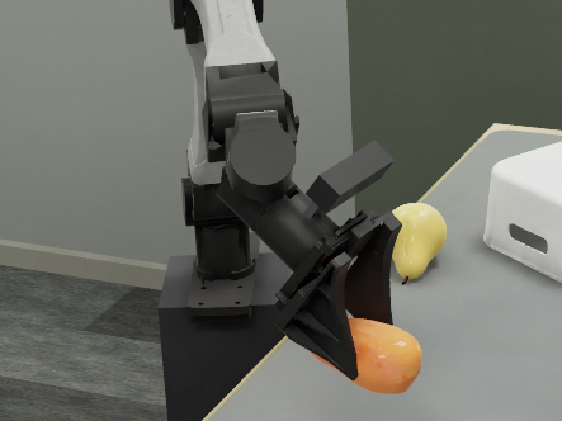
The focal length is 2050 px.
[INFO] nearer to lens (the surface at (501, 129) / the surface at (390, 254)): the surface at (390, 254)
[INFO] the surface at (534, 370) z distance from camera: 6.8ft
[INFO] the surface at (231, 332) camera depth: 7.4ft
